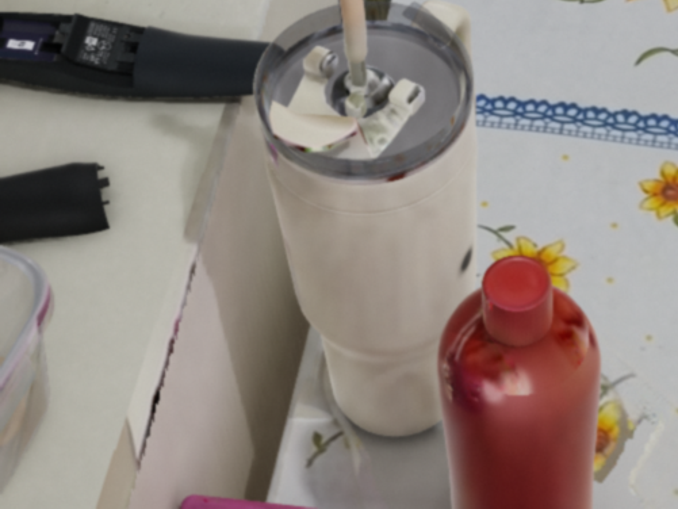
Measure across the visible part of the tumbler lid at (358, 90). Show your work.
True span ~ 10.4 cm
Edge pixels: (253, 90), (473, 90)
Apparent span = 473 - 253 = 220 px
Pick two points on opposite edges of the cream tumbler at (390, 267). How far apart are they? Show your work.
True span ~ 9.7 cm
Edge pixels: (294, 288), (476, 250)
Apparent span = sqrt((476 - 294)**2 + (288 - 250)**2) = 186 px
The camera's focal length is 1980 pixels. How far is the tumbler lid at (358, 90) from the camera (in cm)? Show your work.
Depth = focal length * true span / apparent span = 1980 * 10.4 / 220 = 93.6 cm
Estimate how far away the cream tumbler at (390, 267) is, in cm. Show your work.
Depth = focal length * true span / apparent span = 1980 * 9.7 / 186 = 103.3 cm
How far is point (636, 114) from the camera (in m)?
1.26
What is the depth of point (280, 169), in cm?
94.1
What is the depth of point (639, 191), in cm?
122.6
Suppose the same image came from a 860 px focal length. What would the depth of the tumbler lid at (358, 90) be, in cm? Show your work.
Depth = focal length * true span / apparent span = 860 * 10.4 / 220 = 40.7 cm
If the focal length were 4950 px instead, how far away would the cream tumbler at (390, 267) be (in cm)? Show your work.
Depth = focal length * true span / apparent span = 4950 * 9.7 / 186 = 258.1 cm
